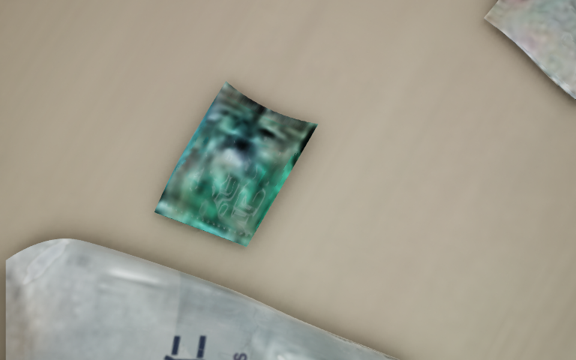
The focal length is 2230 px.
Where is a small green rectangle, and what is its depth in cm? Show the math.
Position in the image: (211, 172)
Opposite edges: (198, 228), (267, 108)
Apparent size = √((267 - 198)² + (228 - 108)²) = 138 px
Real size ≈ 5.1 cm
Distance from the camera = focal length × real size / apparent size = 2230 × 5.1 / 138 = 82.4 cm
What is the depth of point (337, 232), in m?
0.780
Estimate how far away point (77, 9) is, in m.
0.807
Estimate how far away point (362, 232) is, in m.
0.781
